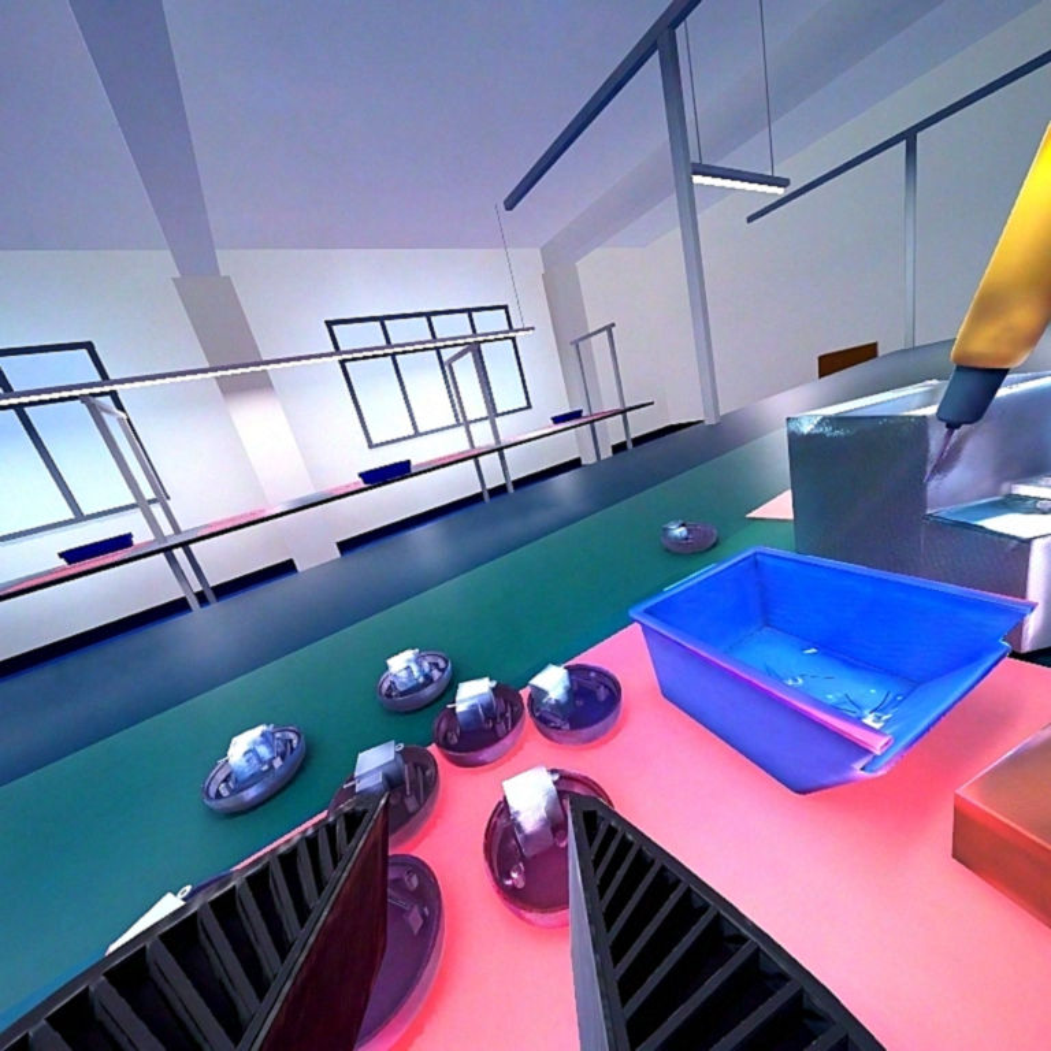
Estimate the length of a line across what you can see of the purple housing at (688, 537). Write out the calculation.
Real span ≈ 6.4 cm
Opposite edges: (661, 537), (715, 537)
Span in pixels = 715 - 661 = 54 px
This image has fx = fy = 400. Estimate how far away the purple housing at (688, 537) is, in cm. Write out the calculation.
Depth = focal length × real span / span in pixels = 400 × 6.4 / 54 = 47.4 cm
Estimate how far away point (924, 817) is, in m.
0.168
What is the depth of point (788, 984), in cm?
3.9
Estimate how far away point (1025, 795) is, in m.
0.138
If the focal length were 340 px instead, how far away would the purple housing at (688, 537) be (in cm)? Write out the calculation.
Depth = focal length × real span / span in pixels = 340 × 6.4 / 54 = 40.3 cm
